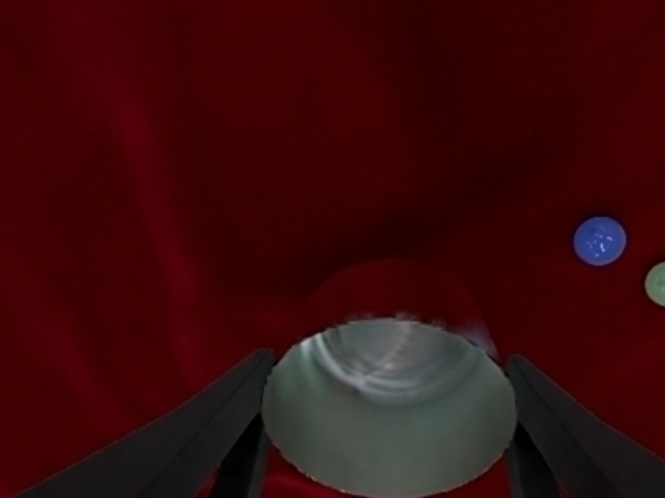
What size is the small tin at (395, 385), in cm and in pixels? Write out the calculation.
Real span ~ 5.2 cm
Edge pixels: (293, 329), (507, 446)
Span in the image = sqrt((507 - 293)**2 + (446 - 329)**2) = 244 px
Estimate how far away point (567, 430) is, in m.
0.08
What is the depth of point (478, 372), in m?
0.13
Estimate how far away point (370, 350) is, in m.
0.13
